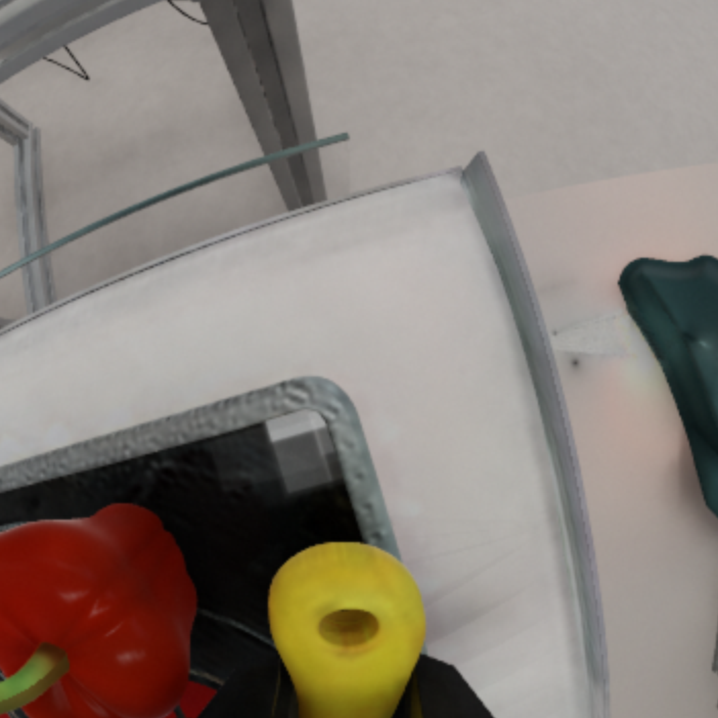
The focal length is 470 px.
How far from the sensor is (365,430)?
12.0cm

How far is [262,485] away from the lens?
0.378 feet

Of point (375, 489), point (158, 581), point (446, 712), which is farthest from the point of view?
point (375, 489)

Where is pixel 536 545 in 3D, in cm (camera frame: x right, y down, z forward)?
(5.1, 5.2, 11.9)

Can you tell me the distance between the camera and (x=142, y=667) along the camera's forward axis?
61 millimetres

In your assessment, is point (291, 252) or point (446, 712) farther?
point (291, 252)

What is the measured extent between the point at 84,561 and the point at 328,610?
4.2cm

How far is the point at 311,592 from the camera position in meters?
0.07

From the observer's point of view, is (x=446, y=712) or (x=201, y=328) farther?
(x=201, y=328)

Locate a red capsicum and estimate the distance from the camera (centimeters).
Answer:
(46, 629), 6.0 centimeters

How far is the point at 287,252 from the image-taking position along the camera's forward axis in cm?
12.2

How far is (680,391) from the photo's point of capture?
636 millimetres

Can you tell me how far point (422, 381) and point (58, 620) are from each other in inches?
3.89

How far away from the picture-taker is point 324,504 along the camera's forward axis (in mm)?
115

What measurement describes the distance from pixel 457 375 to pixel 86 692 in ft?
0.37

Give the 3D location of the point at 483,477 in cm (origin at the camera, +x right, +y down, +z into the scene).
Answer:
(3.3, 3.2, 12.0)

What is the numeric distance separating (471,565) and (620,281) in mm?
678

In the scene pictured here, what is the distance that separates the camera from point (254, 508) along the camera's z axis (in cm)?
11.5
